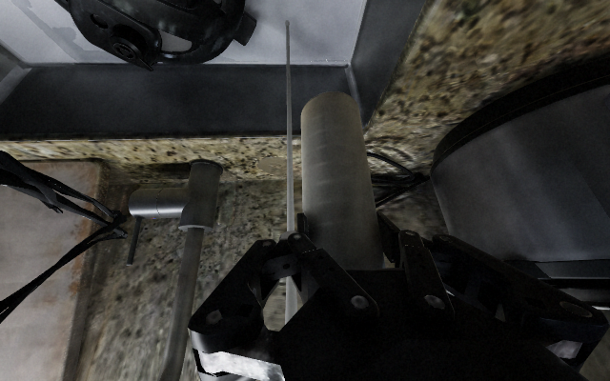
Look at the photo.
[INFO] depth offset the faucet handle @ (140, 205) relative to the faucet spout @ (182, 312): 42 millimeters
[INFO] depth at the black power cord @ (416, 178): 376 millimeters
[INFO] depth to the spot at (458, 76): 201 millimeters
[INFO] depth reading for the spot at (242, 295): 76 millimeters
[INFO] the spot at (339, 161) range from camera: 151 millimeters
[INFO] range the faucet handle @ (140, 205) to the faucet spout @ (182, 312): 160 millimeters
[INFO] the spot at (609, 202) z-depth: 145 millimeters
